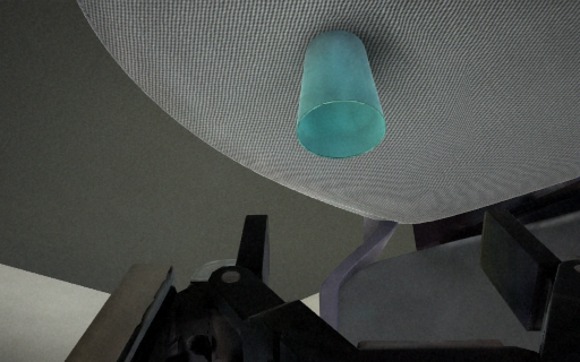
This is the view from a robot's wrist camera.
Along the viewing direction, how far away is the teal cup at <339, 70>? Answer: Approximately 25 centimetres
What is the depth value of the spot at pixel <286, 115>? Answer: Approximately 34 centimetres
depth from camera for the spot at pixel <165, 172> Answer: Approximately 120 centimetres
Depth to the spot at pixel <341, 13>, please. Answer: Approximately 27 centimetres
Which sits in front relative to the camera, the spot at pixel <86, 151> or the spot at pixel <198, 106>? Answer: The spot at pixel <198, 106>
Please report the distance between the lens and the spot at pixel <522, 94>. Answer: Approximately 32 centimetres
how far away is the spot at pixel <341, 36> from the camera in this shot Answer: Approximately 28 centimetres
